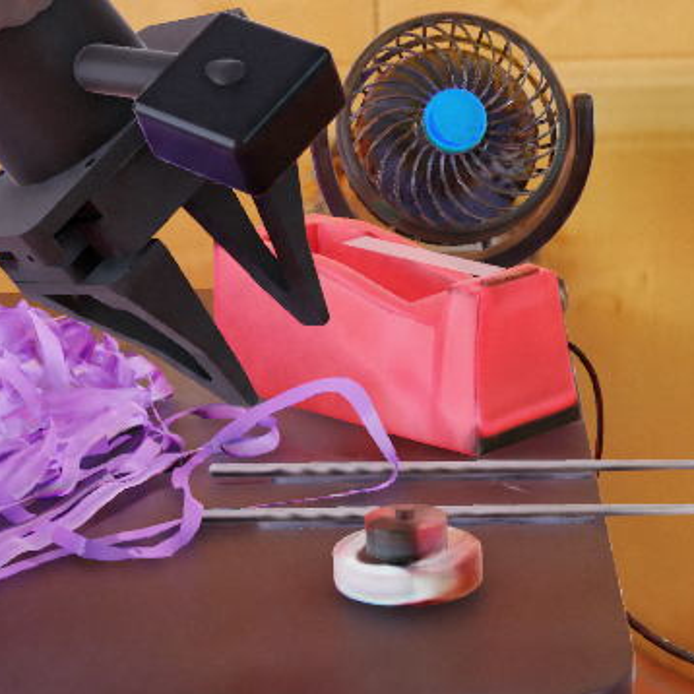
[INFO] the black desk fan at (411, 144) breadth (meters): 0.121
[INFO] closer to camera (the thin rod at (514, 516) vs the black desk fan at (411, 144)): thin rod
